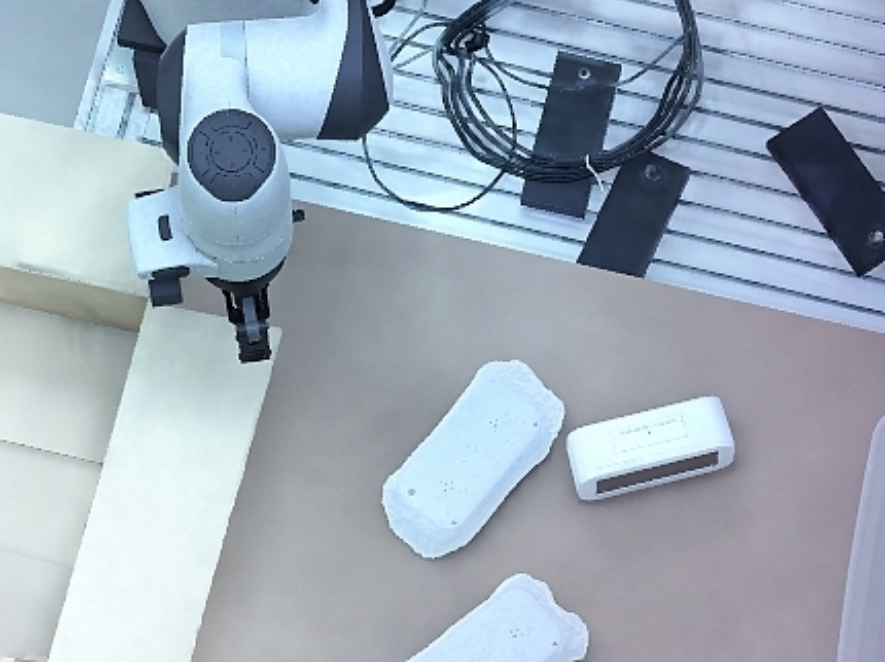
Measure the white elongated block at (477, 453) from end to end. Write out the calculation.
Physical size ~ 18.3 cm
Opposite edges: (405, 541), (539, 380)
Size in the image = sqrt((539 - 405)**2 + (541 - 380)**2) = 209 px
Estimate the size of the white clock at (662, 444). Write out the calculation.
Physical size ~ 14.0 cm
Opposite edges: (572, 467), (730, 428)
Size in the image = sqrt((730 - 572)**2 + (467 - 428)**2) = 163 px
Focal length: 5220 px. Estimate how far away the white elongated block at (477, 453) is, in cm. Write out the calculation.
Depth = focal length * physical size / size in the image = 5220 * 18.3 / 209 = 457.1 cm
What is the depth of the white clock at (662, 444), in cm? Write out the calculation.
Depth = focal length * physical size / size in the image = 5220 * 14.0 / 163 = 448.3 cm
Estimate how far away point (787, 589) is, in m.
4.493
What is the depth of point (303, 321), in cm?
459.3
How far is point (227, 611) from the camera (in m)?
4.516
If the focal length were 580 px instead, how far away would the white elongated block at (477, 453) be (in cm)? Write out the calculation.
Depth = focal length * physical size / size in the image = 580 * 18.3 / 209 = 50.8 cm
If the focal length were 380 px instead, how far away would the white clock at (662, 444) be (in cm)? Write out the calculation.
Depth = focal length * physical size / size in the image = 380 * 14.0 / 163 = 32.6 cm
